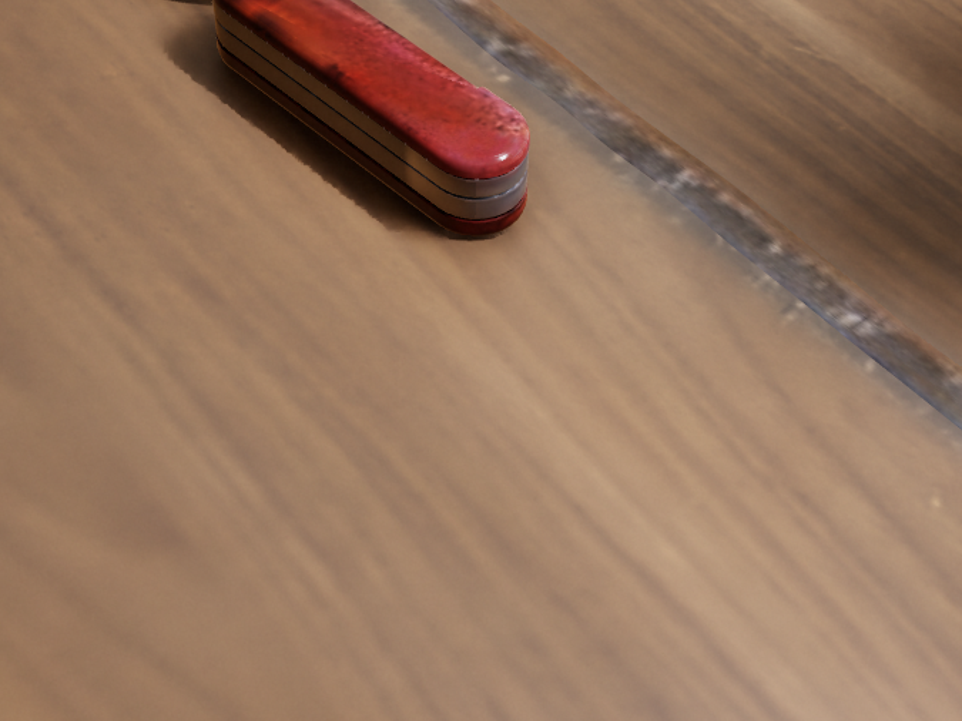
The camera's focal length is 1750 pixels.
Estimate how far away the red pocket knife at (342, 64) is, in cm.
49.2
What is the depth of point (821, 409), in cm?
42.8
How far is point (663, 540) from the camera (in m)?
0.40
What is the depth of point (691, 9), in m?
0.54
